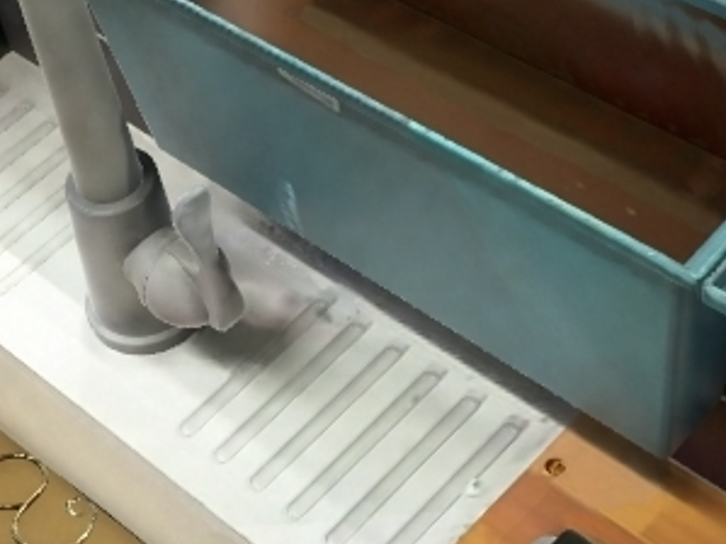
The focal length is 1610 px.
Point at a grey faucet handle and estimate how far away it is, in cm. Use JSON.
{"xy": [178, 282], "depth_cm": 56.9}
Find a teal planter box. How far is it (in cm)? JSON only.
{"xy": [423, 115], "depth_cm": 53.9}
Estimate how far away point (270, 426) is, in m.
0.594
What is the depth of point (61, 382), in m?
0.625
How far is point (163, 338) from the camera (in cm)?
62.0
